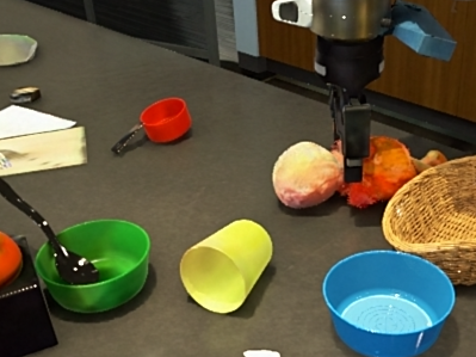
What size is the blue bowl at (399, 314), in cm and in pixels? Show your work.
Real size ≈ 11.7 cm
Opposite edges: (328, 274), (439, 330)
Apparent size = sqrt((439 - 328)^2 + (330 - 274)^2) = 124 px
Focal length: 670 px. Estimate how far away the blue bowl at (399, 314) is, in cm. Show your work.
Depth = focal length * real size / apparent size = 670 * 11.7 / 124 = 63.2 cm
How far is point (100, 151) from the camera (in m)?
1.004
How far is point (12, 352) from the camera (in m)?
0.633
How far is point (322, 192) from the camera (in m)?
0.796
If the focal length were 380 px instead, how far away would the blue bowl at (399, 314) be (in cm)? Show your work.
Depth = focal length * real size / apparent size = 380 * 11.7 / 124 = 35.9 cm
